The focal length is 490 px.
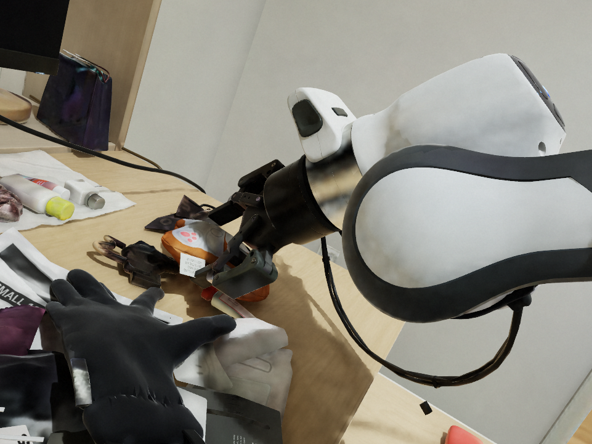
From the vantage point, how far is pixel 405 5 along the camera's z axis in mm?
1348

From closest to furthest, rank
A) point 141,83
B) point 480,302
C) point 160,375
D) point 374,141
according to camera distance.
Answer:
point 480,302 < point 160,375 < point 374,141 < point 141,83

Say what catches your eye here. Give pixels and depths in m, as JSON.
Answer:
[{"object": "black glove", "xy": [89, 318], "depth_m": 0.339}, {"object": "dark purple container", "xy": [69, 103], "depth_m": 0.758}, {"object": "black hair clip", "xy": [133, 256], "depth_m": 0.505}, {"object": "purple cloth", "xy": [17, 319], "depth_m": 0.342}]

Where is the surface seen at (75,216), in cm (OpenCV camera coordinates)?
(-25.9, -0.7, 56.7)

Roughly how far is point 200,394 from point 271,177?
0.196 m

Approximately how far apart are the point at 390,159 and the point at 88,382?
211 millimetres

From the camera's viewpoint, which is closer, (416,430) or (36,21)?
(36,21)

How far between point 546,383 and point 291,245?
103.2cm

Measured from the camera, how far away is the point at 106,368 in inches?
11.16

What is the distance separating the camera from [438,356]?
58.05 inches

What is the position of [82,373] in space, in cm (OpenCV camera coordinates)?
(-12.0, 8.5, 27.1)

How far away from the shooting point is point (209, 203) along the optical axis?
0.782 m

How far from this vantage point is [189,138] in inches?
58.18

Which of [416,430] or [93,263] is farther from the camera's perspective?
[416,430]

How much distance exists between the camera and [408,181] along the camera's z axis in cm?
25.7

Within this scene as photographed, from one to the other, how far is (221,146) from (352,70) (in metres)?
0.508

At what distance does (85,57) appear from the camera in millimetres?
839

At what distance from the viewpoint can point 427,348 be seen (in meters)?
1.485
